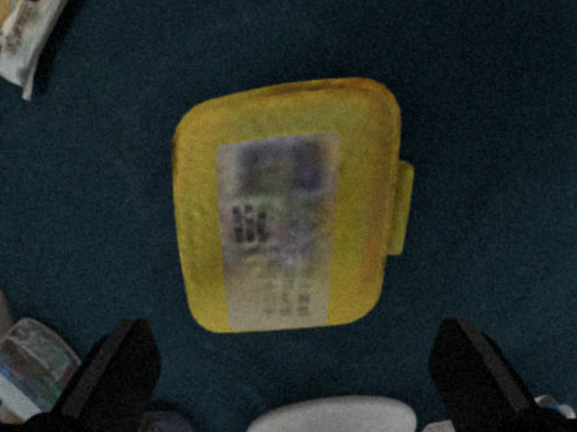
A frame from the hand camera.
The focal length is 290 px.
the white snack packet at (28, 50) camera distance	82 millimetres.
the point at (350, 431) along-axis offset from the fingertips	46 millimetres.
required gripper move to reach the point at (366, 403)	54 millimetres right, 123 millimetres down, 59 millimetres forward.
measured fingertip distance to the point at (228, 302)	35 millimetres.
TCP lateral offset to the white snack packet at (28, 50)	140 millimetres left.
